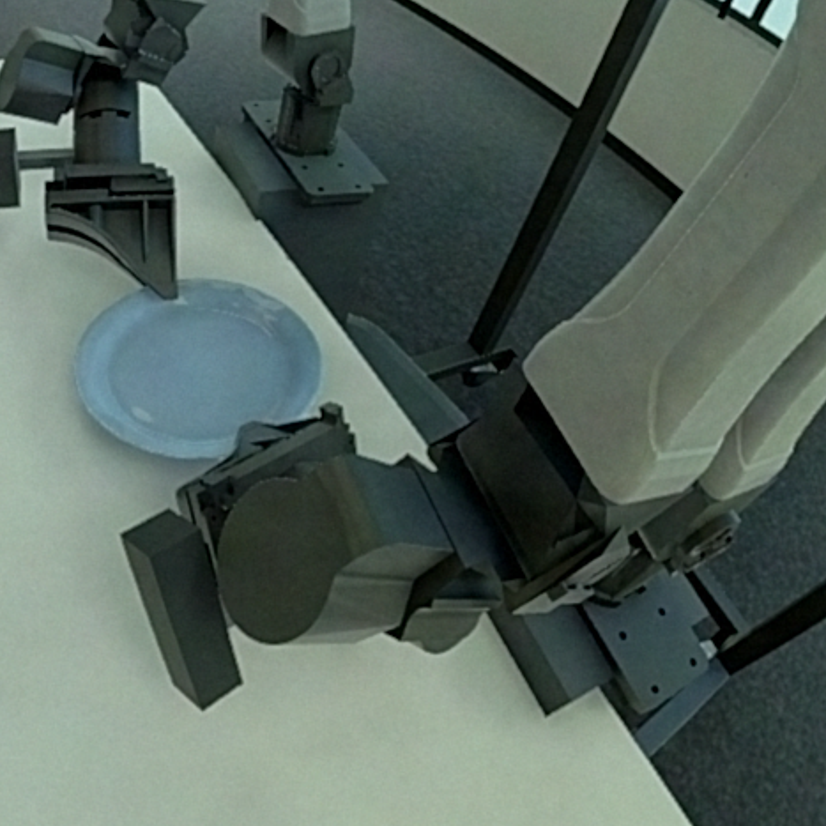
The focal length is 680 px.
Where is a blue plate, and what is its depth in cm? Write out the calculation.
Pixel: (154, 402)
Opposite edges: (74, 367), (323, 367)
Size in pixels = 323 - 74 = 249 px
True size ≈ 17.4 cm
Depth = focal length × true size / size in pixels = 680 × 17.4 / 249 = 47.5 cm
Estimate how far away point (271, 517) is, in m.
0.230
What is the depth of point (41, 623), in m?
0.359
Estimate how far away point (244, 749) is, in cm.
34.8
